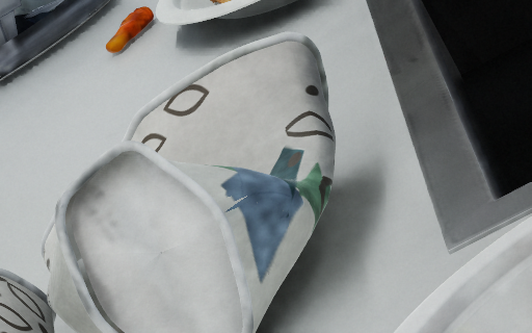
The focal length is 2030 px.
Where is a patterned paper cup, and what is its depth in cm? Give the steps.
Position in the image: (126, 222)
Edges: (119, 142), (303, 248)
Size in the image = √((303 − 119)² + (248 − 142)²) = 212 px
Real size ≈ 5.6 cm
Distance from the camera = focal length × real size ÷ size in the image = 2030 × 5.6 ÷ 212 = 53.6 cm
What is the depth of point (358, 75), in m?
0.702
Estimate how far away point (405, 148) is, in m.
0.615
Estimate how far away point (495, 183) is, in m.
0.554
